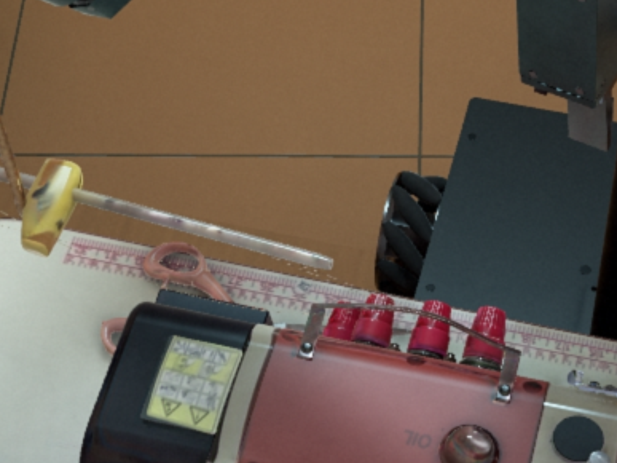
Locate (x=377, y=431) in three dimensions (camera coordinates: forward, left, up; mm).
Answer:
(889, -38, -110)

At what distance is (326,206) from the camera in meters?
2.199

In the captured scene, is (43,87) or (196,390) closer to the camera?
(196,390)

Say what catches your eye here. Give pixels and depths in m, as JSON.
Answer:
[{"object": "pink-handled scissors", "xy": [212, 284], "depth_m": 1.227}, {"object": "thread stand", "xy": [40, 208], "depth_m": 0.743}]

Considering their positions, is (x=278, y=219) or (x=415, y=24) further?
(x=415, y=24)

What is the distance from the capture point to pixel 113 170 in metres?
2.257

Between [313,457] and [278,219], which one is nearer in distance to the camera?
[313,457]

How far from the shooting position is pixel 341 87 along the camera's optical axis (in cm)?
231.4

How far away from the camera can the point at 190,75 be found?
2.343 m

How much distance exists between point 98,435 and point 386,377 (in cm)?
16.4

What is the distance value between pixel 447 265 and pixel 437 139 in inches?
18.01

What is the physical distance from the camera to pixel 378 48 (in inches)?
92.48

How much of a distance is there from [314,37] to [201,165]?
275 mm

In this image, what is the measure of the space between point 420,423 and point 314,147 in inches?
54.55

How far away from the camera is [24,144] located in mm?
2293

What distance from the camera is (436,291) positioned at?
5.929 feet

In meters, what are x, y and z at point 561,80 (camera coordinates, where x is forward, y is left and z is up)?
(0.821, -0.129, 0.077)

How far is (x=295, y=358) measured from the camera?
918mm
